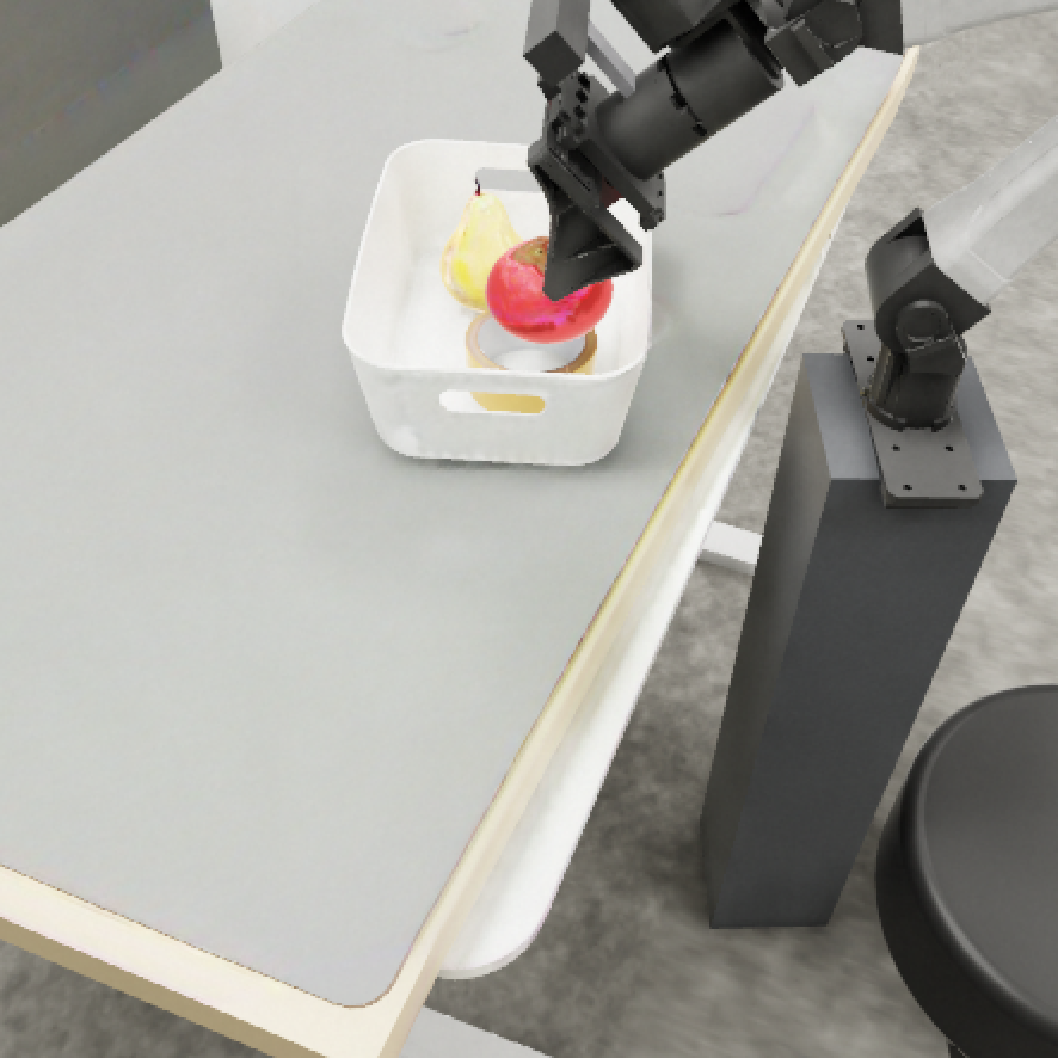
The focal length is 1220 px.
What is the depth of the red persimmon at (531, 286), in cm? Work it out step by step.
Actual size ≈ 8.0 cm
Opposite edges: (495, 262), (592, 327)
Size in the image = √((592 − 495)² + (327 − 262)²) = 117 px
Depth = focal length × actual size / size in the image = 1220 × 8.0 / 117 = 83.4 cm
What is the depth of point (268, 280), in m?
0.997
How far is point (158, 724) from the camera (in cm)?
70.9
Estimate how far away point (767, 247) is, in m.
1.078
